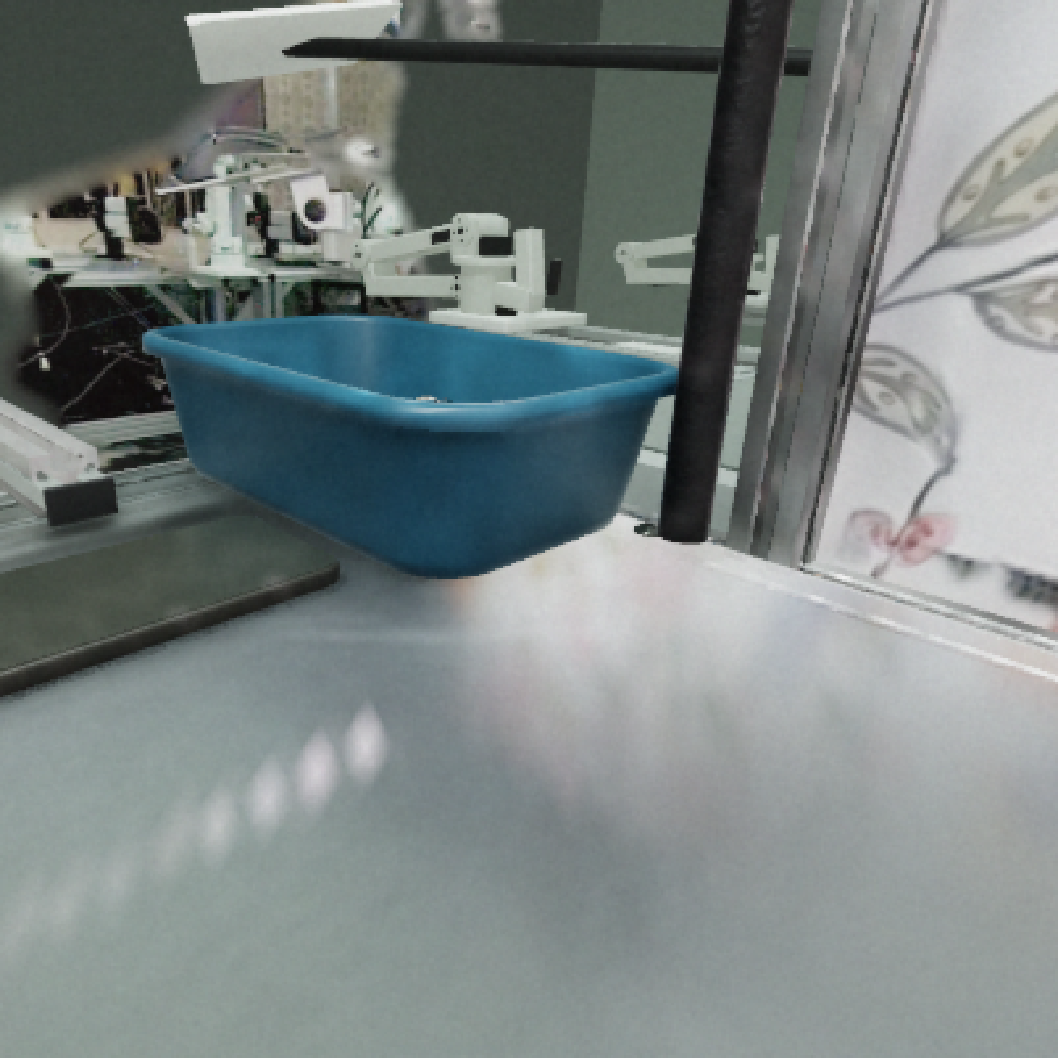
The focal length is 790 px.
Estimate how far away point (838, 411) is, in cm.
32.2
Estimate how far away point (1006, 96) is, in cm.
27.2
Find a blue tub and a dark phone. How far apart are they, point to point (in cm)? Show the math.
Blue tub: pixel (351, 443), depth ≈ 29.6 cm
Dark phone: pixel (203, 572), depth ≈ 28.8 cm
Offset in the image plane ≈ 7.1 cm
Depth offset = 29.6 - 28.8 = 0.8 cm
Distance = √(offset in the image plane² + depth offset²) = √(7.1² + 0.8²) = 7.1 cm
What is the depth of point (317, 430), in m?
0.310
